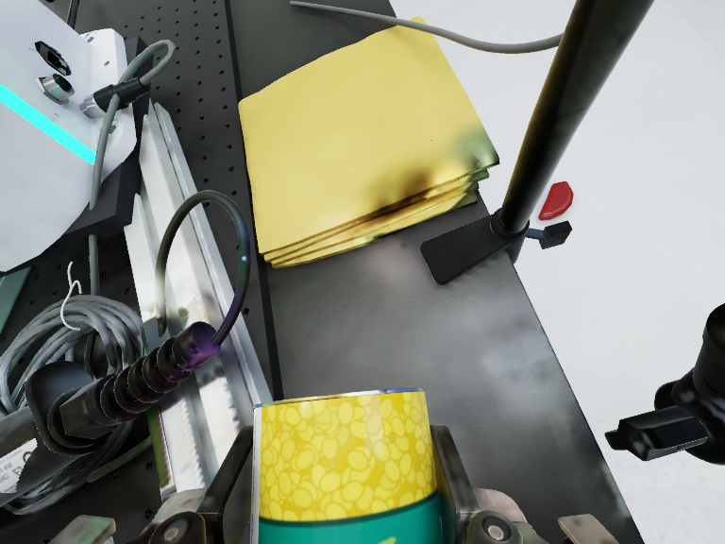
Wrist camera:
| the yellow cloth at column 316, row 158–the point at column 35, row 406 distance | 8.3 in. |
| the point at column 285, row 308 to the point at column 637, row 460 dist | 34.3 in. |
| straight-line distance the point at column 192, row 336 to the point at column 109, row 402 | 2.2 in. |
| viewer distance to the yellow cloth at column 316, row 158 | 9.8 in. |
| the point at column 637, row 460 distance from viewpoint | 27.7 in. |
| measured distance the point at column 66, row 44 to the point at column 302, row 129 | 7.4 in. |
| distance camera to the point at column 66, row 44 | 10.0 in. |
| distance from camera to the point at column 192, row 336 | 5.7 in. |
